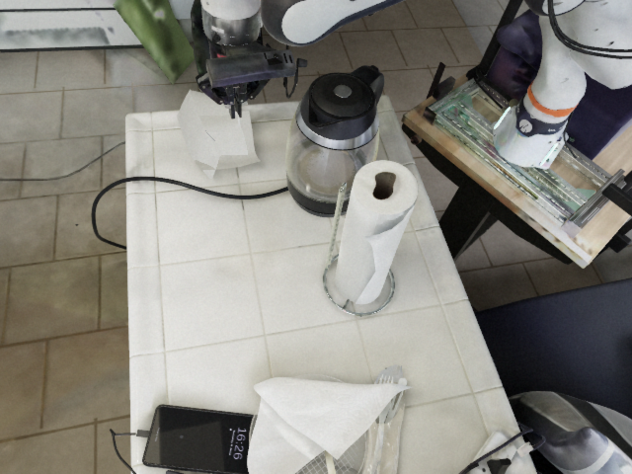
Operator: Distance of the white paper towel roll at (362, 240) from the lens? Answer in inches.
Robot: About 24.8 inches
Operator: Ranking the white paper sheet at (226, 144) and the green bag at (146, 20) by distance from the camera, which comes out farther?
Robot: The green bag
Operator: farther from camera: the folded white paper towel at (302, 420) or the kettle stand cable at (98, 235)?
Robot: The kettle stand cable
Operator: How far away from the viewer does point (64, 387) sit? Answer in inches.
Robot: About 62.2 inches
Operator: What's the depth of point (624, 332) in this frame? Answer in inches.
Robot: About 54.5 inches
Operator: If I drew a straight line from point (110, 169) to the white paper sheet at (226, 144), how long would it be? Answer in inches.
Robot: About 53.6 inches
